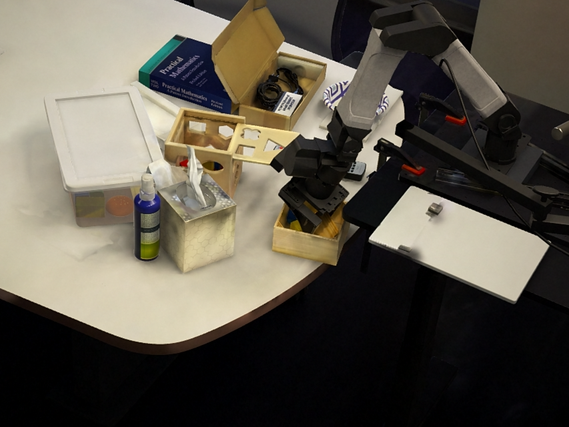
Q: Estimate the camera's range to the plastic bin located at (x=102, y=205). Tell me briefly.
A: The depth of the plastic bin located at (x=102, y=205) is 2.50 meters.
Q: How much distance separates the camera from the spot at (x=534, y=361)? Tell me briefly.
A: The spot at (x=534, y=361) appears at a camera distance of 3.41 meters.
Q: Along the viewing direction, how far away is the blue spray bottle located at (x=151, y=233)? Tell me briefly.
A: The blue spray bottle located at (x=151, y=233) lies at roughly 2.42 meters from the camera.
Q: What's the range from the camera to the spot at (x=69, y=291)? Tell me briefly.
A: From where the picture was taken, the spot at (x=69, y=291) is about 2.39 meters away.
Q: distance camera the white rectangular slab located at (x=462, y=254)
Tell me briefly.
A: Along the camera's viewing axis, the white rectangular slab located at (x=462, y=254) is 2.31 meters out.
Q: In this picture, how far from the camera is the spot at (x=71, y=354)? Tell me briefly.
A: Along the camera's viewing axis, the spot at (x=71, y=354) is 3.30 meters out.
